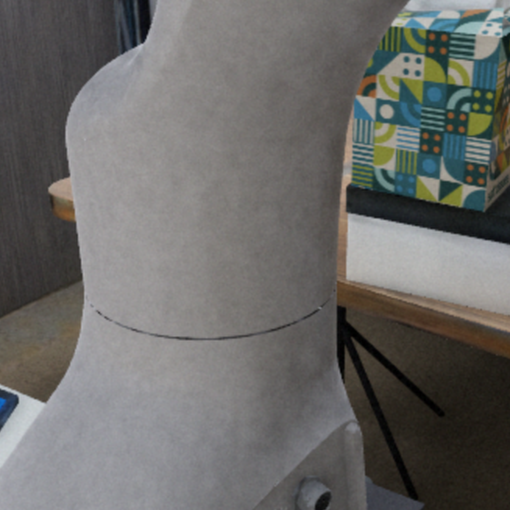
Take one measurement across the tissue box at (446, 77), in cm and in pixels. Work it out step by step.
Physical span: about 13.8 cm
Opposite edges: (431, 200), (455, 11)
Span in pixels = sqrt((455 - 431)^2 + (200 - 11)^2) = 191 px
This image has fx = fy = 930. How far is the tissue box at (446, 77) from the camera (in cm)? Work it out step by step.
Distance = focal length * physical span / span in pixels = 930 * 13.8 / 191 = 67.2 cm
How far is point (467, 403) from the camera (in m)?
2.186
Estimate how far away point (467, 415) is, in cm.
214.1
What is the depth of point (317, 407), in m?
0.406
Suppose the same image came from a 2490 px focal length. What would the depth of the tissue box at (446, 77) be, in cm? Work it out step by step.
Distance = focal length * physical span / span in pixels = 2490 * 13.8 / 191 = 179.9 cm
